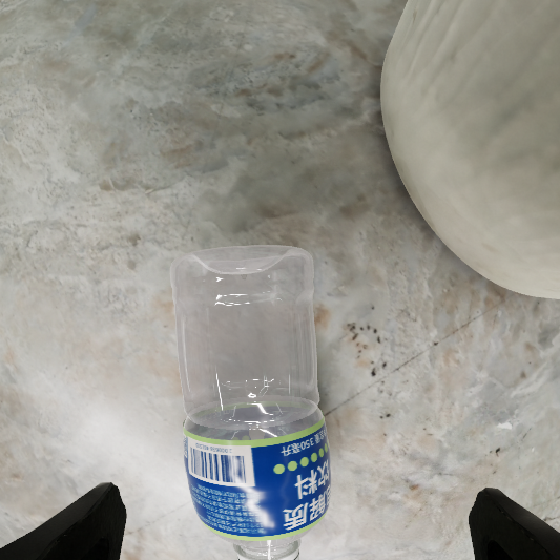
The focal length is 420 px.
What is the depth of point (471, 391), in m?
0.217
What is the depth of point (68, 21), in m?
0.214
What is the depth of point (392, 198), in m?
0.223
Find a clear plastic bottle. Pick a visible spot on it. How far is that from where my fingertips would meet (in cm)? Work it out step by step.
Where the fingertips would meet: at (297, 513), depth ≈ 8.8 cm
Clear plastic bottle: at (251, 450), depth ≈ 14.2 cm
Forward = object depth − fingertip depth = 14.2 − 8.8 = 5.4 cm
Right of the fingertips ≈ -1.7 cm
Down from the fingertips ≈ 0.9 cm
Distance = √(forward² + right² + down²) = √(5.4² + (-1.7)² + 0.9²) = 5.7 cm
